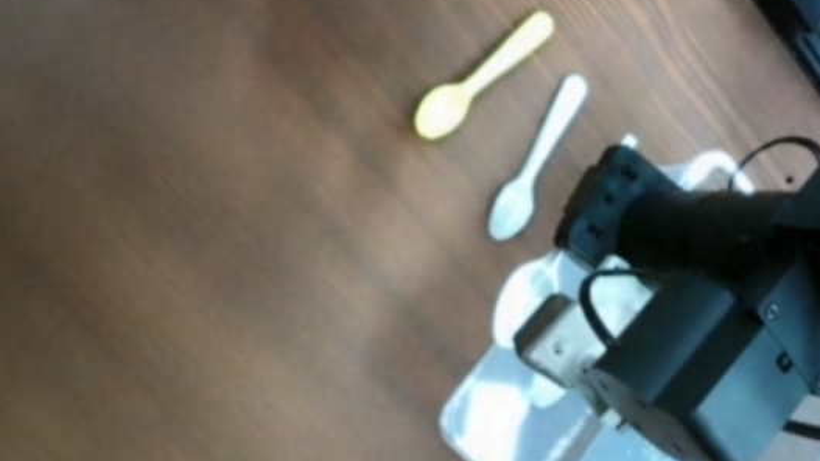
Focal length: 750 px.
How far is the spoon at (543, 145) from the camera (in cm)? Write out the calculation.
Physical size ≈ 15.8 cm
Opposite edges: (497, 239), (578, 76)
Size in pixels = √((578 - 497)² + (239 - 76)²) = 182 px
Distance = focal length × physical size / size in pixels = 750 × 15.8 / 182 = 65.1 cm
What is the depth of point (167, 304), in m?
0.517
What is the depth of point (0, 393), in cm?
47.6
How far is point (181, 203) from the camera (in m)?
0.523
